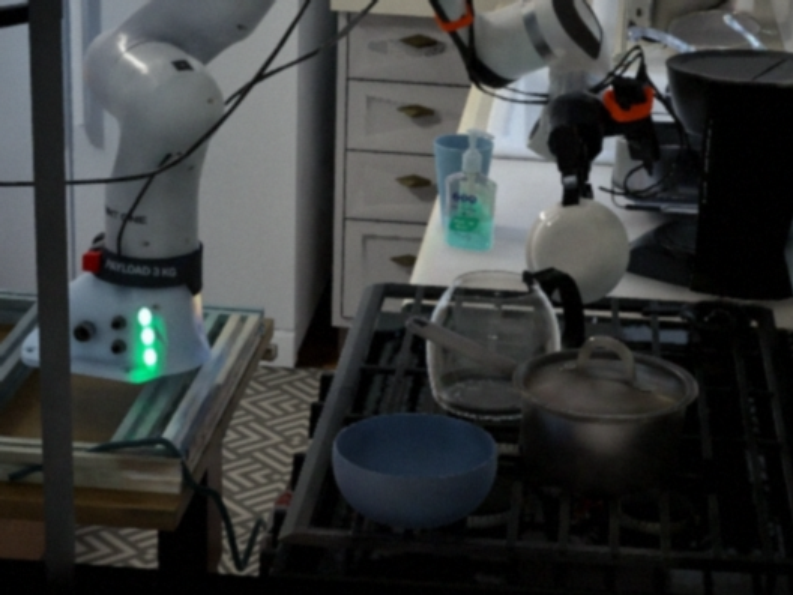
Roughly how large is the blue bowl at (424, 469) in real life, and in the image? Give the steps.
Real span ≈ 15.9 cm
Edge pixels: (333, 471), (495, 471)
Span in the image = 495 - 333 = 162 px
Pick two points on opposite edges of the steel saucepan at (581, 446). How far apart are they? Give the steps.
Real span ≈ 16.4 cm
Edge pixels: (522, 442), (678, 454)
Span in the image = sqrt((678 - 522)^2 + (454 - 442)^2) = 156 px
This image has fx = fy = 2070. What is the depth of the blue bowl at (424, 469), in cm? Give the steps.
Distance = focal length * real span / span in the image = 2070 * 15.9 / 162 = 203.2 cm
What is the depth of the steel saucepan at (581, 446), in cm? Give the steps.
Distance = focal length * real span / span in the image = 2070 * 16.4 / 156 = 217.6 cm
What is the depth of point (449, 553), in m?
2.027
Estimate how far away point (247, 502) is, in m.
4.207
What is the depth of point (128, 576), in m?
1.945
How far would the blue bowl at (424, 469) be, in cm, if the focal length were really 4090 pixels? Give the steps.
Distance = focal length * real span / span in the image = 4090 * 15.9 / 162 = 401.4 cm
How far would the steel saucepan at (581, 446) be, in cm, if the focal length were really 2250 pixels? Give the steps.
Distance = focal length * real span / span in the image = 2250 * 16.4 / 156 = 236.5 cm
